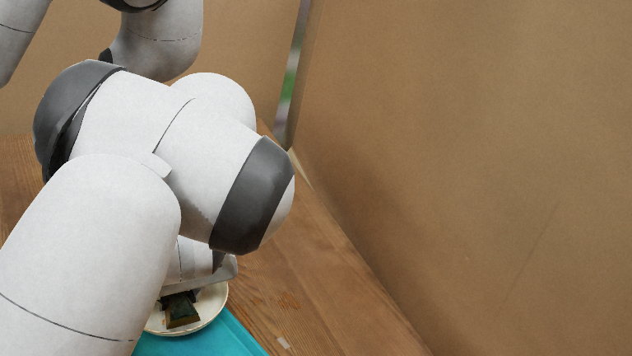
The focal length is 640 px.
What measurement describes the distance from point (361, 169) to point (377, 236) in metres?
0.150

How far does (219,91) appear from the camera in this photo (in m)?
0.596

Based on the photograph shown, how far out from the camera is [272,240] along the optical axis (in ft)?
4.384

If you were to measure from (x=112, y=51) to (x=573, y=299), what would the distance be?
2.403 ft

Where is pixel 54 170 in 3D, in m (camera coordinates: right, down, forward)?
(-0.203, -0.005, 0.497)

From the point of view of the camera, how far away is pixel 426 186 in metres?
1.163

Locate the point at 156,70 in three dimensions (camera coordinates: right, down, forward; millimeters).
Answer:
(-220, -148, 883)

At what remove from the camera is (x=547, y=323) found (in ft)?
3.093

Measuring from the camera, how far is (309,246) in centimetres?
134.5

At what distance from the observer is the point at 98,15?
1.348m

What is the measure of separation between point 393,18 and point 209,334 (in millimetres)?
677

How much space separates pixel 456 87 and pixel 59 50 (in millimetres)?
838

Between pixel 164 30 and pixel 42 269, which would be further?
pixel 164 30

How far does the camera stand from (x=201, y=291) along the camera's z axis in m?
1.093

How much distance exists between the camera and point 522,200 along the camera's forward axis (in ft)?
3.164

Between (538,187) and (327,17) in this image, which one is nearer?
(538,187)

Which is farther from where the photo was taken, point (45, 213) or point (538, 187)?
point (538, 187)

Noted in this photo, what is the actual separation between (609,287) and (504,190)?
21.4 centimetres

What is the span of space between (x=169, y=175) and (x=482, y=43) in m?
0.682

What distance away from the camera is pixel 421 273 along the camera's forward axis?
1197mm

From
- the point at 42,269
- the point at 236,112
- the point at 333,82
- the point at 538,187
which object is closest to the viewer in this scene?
the point at 42,269

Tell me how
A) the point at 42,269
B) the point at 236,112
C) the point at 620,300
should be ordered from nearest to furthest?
the point at 42,269
the point at 236,112
the point at 620,300

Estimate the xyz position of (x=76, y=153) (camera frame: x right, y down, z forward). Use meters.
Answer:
(-0.176, -0.018, 0.470)
